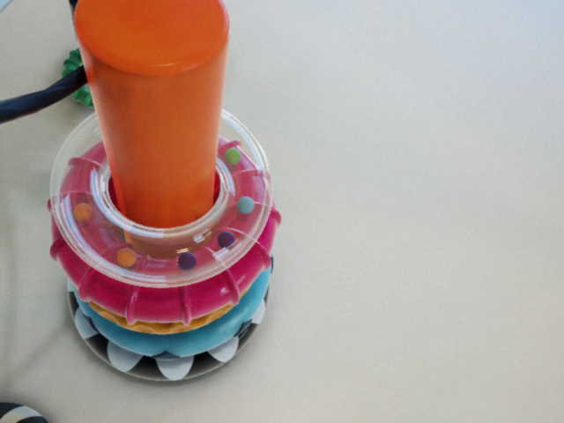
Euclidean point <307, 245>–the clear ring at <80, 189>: 16.9 cm
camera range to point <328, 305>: 32.1 cm
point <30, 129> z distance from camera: 34.8 cm
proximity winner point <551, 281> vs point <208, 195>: Point <208, 195>
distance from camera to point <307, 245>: 33.9 cm
